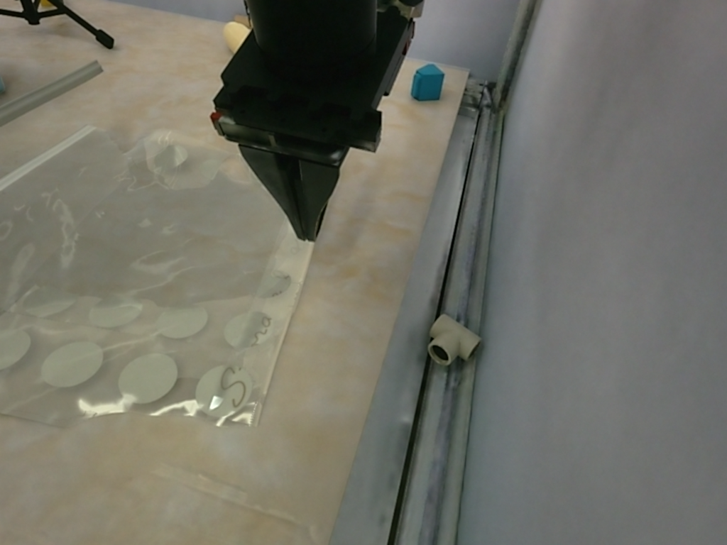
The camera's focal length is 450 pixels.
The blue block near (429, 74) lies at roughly 0.519 m from the camera.
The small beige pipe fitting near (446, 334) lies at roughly 0.318 m from the camera.
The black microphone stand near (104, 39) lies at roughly 0.557 m from the camera.
